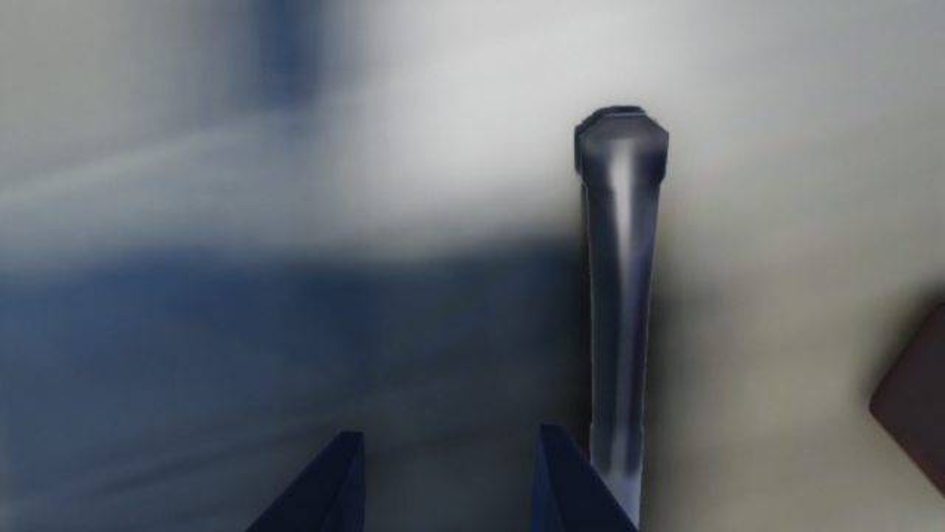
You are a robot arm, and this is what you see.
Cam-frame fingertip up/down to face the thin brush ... Up
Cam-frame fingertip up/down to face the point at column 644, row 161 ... Up
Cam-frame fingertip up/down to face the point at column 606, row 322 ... Up
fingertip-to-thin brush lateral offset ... Right: 0.02 meters
